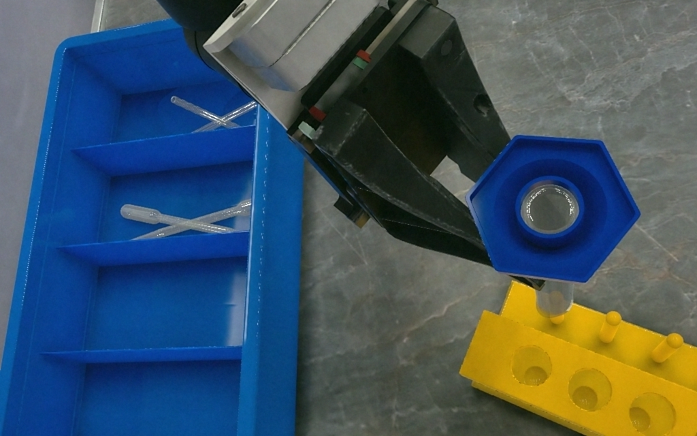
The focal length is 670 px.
Depth check: is the clear measuring cylinder near (522, 197) in front of the clear plastic dropper near (135, 212) from the camera's point of view?
yes

the surface at (255, 407) further than 95 cm from cam
no

Camera-to-surface at (612, 198) range?
Its depth is about 23.0 cm.

depth from camera for the surface at (480, 187)
Roughly 24.4 cm from the viewpoint.

Estimate the distance between the camera and the surface at (79, 114).
56.4 cm.

Tell me the distance between the clear plastic dropper near (135, 212) and the clear measuring cylinder near (522, 197).
Around 40.6 cm.

